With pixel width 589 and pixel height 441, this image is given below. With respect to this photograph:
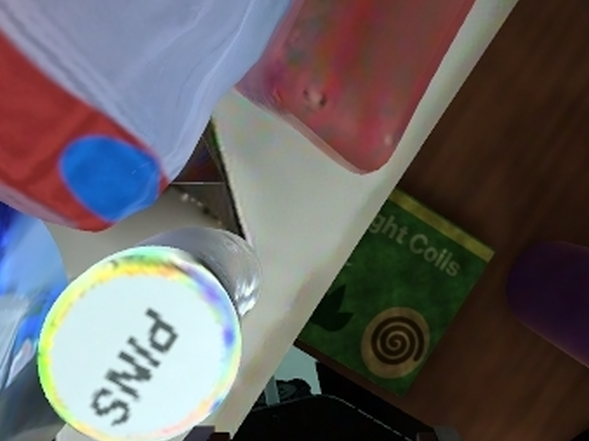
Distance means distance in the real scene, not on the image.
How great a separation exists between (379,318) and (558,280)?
13.9 centimetres

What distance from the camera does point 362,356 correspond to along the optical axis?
579mm

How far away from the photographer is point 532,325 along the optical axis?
0.571 m

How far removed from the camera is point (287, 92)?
0.253 metres

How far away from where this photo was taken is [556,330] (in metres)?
0.515

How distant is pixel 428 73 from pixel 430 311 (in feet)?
1.159

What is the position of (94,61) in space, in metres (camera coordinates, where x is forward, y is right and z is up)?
(0.177, -0.046, 0.036)

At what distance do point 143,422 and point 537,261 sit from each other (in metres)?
0.427

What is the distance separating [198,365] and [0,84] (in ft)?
0.307

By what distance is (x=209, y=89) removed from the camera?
22.4cm

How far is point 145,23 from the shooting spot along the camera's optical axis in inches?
7.06

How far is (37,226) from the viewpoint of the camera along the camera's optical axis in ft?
0.863

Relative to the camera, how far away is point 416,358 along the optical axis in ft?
1.913

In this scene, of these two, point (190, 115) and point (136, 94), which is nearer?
point (136, 94)

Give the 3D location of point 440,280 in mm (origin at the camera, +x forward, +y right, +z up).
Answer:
(579, 115, -47)

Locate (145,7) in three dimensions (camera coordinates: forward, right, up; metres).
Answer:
(0.177, -0.034, 0.048)

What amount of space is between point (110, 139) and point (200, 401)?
8.2 cm

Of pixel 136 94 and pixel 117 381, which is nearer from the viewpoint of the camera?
pixel 136 94

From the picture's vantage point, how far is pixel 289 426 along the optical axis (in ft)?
3.470

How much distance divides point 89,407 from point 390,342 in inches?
15.34
